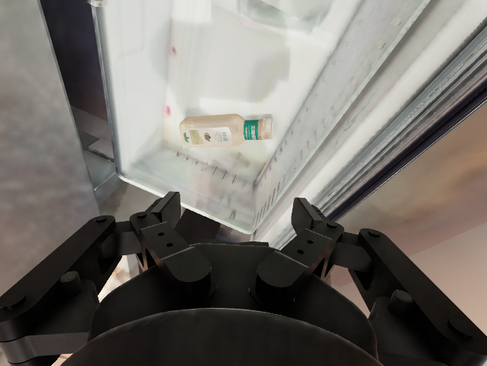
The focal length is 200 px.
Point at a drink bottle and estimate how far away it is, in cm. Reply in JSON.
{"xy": [233, 133], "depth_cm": 40.1}
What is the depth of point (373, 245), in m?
0.089
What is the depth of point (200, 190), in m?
0.480
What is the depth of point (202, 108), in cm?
44.3
